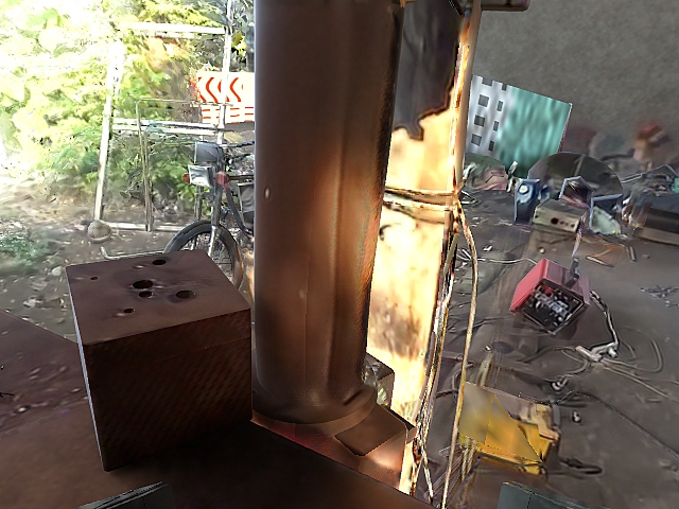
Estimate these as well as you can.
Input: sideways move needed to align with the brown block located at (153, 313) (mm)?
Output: About 74 mm left, I think.
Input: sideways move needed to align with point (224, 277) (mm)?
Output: About 54 mm left, I think.
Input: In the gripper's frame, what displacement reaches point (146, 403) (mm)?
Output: Move 76 mm left, 27 mm down and 60 mm forward.
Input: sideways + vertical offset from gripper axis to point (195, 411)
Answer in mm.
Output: You'd move 61 mm left and 41 mm down.
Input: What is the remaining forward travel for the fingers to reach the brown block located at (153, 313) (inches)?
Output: I'd say 3.0 in.
